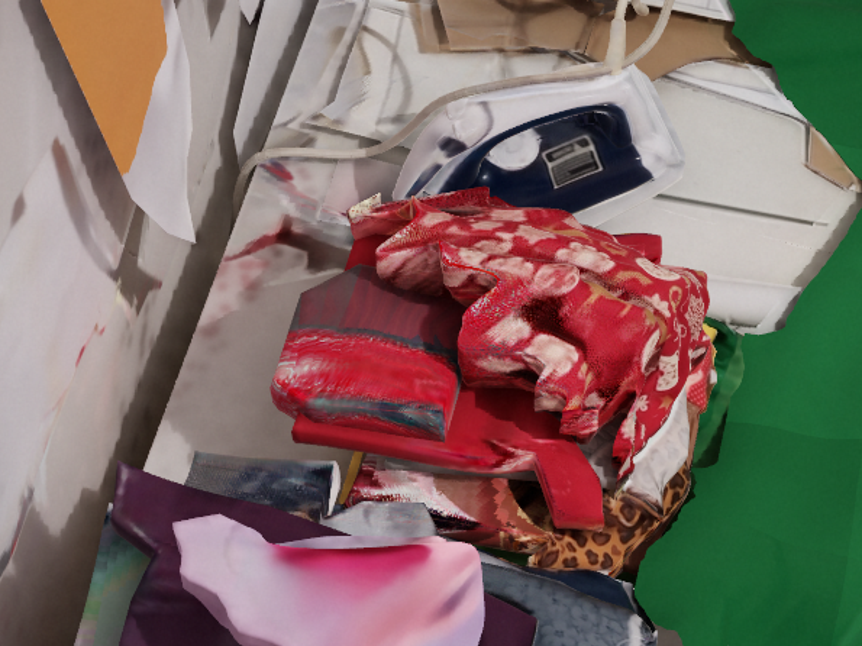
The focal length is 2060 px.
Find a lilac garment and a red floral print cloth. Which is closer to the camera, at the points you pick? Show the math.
Lilac garment: at (373, 609), depth: about 115.8 cm
Red floral print cloth: at (348, 346), depth: about 137.2 cm
Depths: 115.8 < 137.2
Closer: lilac garment
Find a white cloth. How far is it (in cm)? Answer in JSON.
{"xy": [672, 438], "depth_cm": 141.7}
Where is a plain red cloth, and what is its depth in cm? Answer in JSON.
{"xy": [519, 439], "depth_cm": 137.1}
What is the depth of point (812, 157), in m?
1.652
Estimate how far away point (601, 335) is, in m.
1.330
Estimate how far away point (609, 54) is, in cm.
151.8
